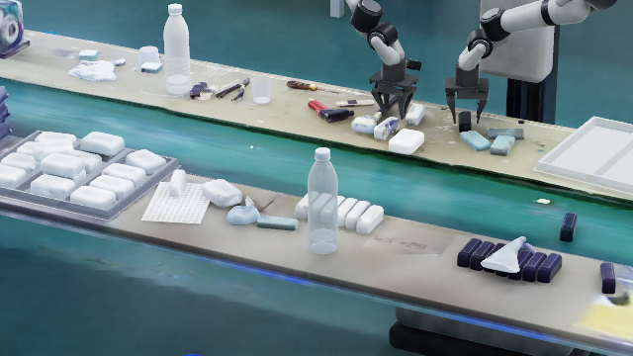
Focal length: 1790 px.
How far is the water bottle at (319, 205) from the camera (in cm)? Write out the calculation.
Physical size ≈ 6.0 cm
Opposite edges: (307, 205), (337, 205)
Size in the image = 337 - 307 = 30 px
Distance from the camera = focal length · physical size / size in the image = 1790 · 6.0 / 30 = 358.0 cm
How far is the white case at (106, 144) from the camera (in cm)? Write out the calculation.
Physical size ≈ 9.5 cm
Opposite edges: (82, 139), (123, 148)
Size in the image = √((123 - 82)² + (148 - 139)²) = 42 px
Distance from the camera = focal length · physical size / size in the image = 1790 · 9.5 / 42 = 404.9 cm
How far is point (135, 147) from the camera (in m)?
4.185
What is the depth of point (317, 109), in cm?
431.9
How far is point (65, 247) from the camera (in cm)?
526.9
